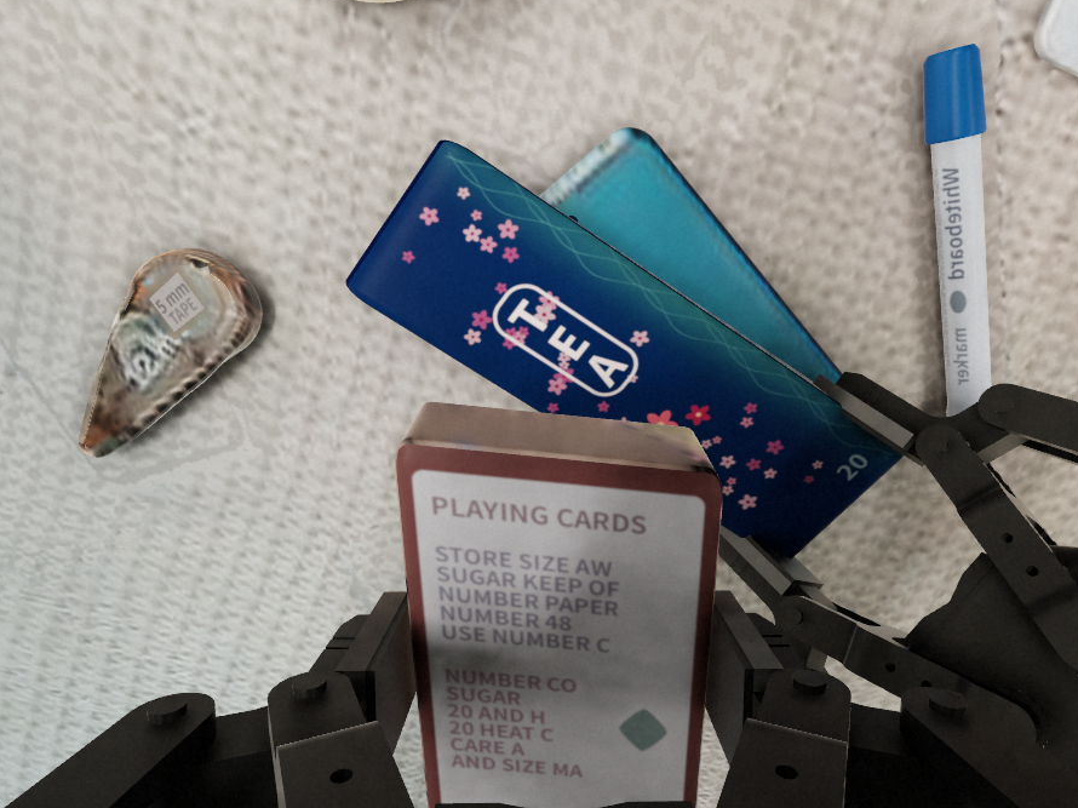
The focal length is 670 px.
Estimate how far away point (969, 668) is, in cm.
17.0
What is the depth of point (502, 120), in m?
0.219
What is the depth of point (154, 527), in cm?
25.6
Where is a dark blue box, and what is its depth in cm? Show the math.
Position in the image: (554, 353)
Endpoints: (392, 209), (841, 512)
Span in the image = √((841 − 392)² + (512 − 209)²) = 542 px
Real span ≈ 16.8 cm
Distance from the camera = focal length × real span / span in the image = 670 × 16.8 / 542 = 20.8 cm
